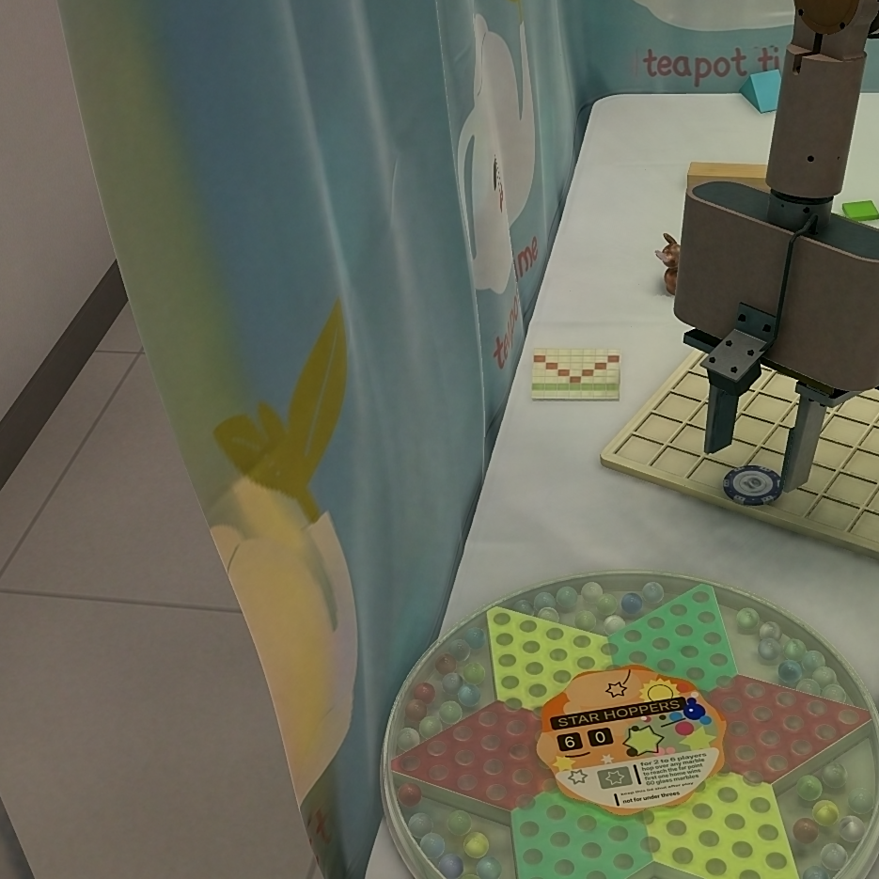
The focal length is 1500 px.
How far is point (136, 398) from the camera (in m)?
2.512
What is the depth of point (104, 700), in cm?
196.4
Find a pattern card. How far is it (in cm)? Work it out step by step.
Location: (575, 375)
Endpoints: (532, 373), (620, 373)
Size in pixels = 620 − 532 = 88 px
Physical size ≈ 6.8 cm
Distance from the camera = focal length × physical size ÷ size in pixels = 1500 × 6.8 ÷ 88 = 115.9 cm
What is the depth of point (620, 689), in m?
0.874
